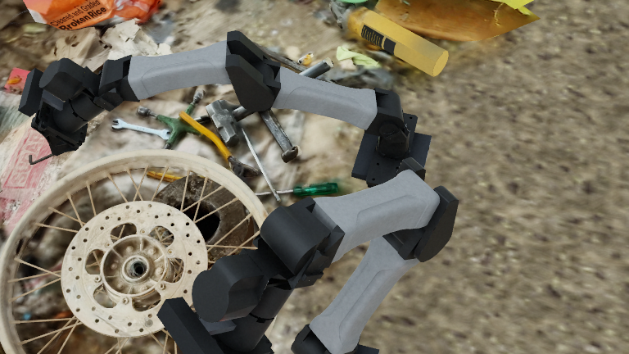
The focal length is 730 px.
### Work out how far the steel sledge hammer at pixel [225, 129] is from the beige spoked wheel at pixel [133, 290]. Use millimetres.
430

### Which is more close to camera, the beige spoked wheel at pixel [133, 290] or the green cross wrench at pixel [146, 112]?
beige spoked wheel

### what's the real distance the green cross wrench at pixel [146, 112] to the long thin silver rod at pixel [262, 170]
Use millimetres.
294

